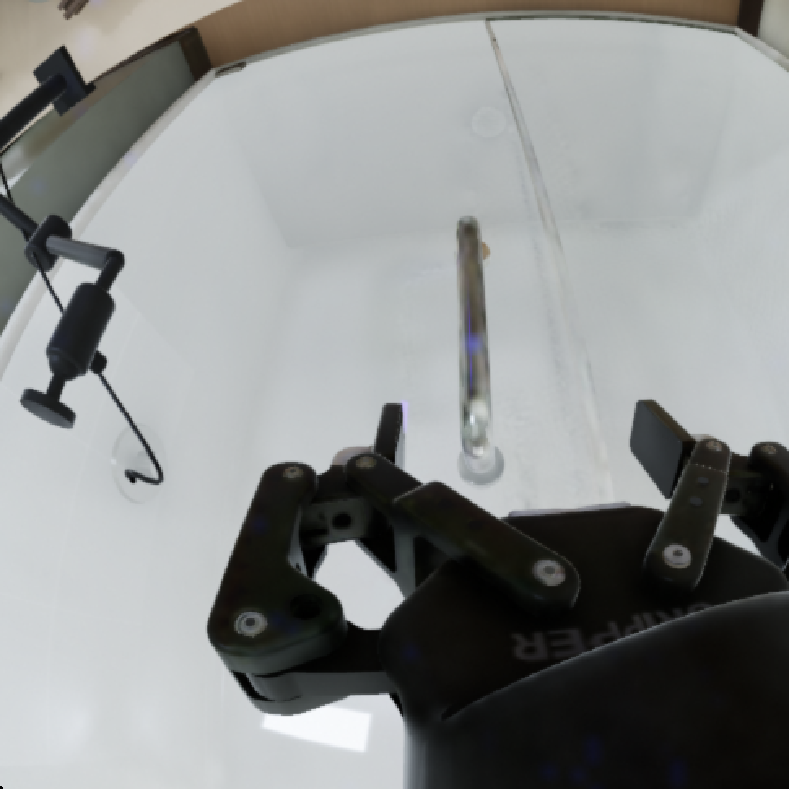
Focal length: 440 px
Give the distance from the end effector fingertips to pixel (x=467, y=278).
1. 16.9 centimetres 2. 3.9 centimetres 3. 8.1 centimetres 4. 1.9 centimetres
-> 1
Along the gripper frame's vertical axis, how far is pixel (x=59, y=345) from where the gripper points? I need it in centimetres.
-> 1.8 centimetres up
how much do i slide the jaws over and up or down so they're lined up on pixel (x=464, y=296)
I need it in centimetres.
-> 1.1 centimetres left and 1.4 centimetres up
How much farther forward along the gripper's axis is pixel (x=464, y=296) than the fingertips?
1. 34.1 centimetres 2. 74.5 centimetres 3. 162.7 centimetres 4. 15.6 centimetres
-> 4
Should the TCP slide left or right to align with pixel (x=59, y=345)?
1. left 2. right
-> 1
